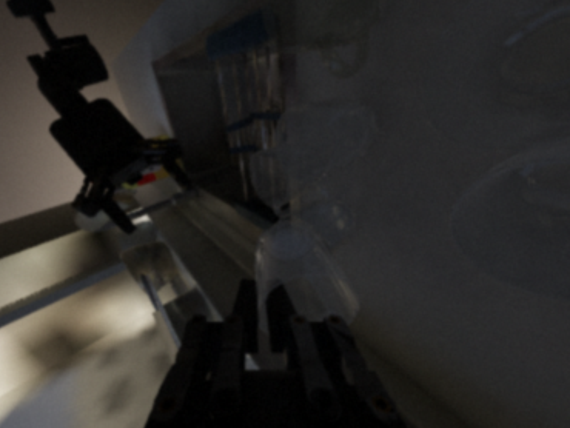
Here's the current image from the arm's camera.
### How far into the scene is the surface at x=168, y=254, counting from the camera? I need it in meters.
0.765 m

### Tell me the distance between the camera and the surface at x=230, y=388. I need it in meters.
0.082 m

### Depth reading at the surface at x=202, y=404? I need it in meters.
0.080 m

